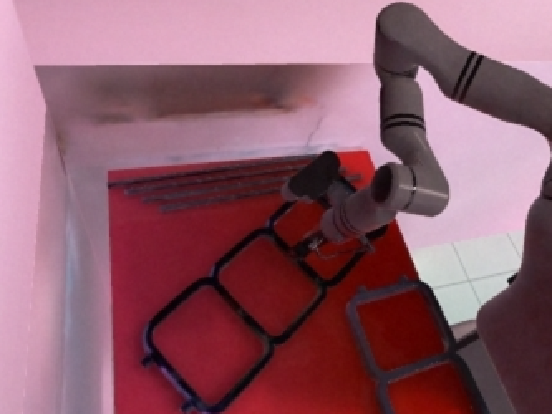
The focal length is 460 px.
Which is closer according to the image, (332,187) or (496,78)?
(496,78)

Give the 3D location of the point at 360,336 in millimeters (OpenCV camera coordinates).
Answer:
(152, 222, 829)

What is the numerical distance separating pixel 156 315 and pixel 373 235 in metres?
0.424

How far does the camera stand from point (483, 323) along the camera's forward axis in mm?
680

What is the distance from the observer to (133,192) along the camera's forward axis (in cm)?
92.0

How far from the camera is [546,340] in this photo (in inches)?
22.15

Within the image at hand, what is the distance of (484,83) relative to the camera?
1.780ft

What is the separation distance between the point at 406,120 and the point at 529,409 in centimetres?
42.1

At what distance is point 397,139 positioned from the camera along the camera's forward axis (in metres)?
0.550

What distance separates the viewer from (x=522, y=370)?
2.010 feet

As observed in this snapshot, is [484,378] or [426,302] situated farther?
[484,378]

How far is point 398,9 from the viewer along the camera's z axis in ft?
1.815

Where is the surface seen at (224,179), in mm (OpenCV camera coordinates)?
(-102, -63, 967)

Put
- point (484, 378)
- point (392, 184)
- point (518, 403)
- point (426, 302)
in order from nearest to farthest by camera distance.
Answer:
point (392, 184)
point (518, 403)
point (426, 302)
point (484, 378)

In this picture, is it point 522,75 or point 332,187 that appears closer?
point 522,75

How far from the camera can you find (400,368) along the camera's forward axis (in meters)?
0.812

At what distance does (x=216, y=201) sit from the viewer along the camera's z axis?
93.8 cm

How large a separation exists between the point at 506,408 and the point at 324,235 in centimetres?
57.8

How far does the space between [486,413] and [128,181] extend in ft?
2.522

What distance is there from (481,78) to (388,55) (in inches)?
4.86

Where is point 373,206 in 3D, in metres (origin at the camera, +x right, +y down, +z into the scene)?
(0.122, -0.004, 0.558)

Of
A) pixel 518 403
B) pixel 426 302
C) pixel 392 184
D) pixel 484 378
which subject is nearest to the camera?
pixel 392 184

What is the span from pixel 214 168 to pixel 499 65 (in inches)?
23.74
